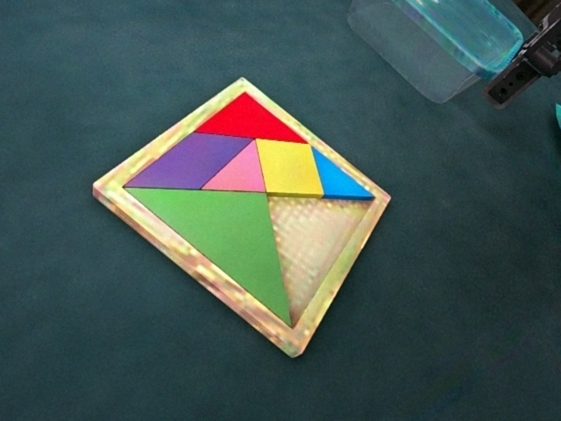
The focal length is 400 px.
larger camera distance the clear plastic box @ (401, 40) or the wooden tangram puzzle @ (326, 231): clear plastic box
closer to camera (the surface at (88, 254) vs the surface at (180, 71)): surface at (88, 254)
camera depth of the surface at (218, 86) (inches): 10
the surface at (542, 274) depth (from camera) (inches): 11
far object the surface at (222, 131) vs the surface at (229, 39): surface at (229, 39)
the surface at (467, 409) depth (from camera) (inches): 8
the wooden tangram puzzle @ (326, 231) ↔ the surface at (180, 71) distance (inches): 5
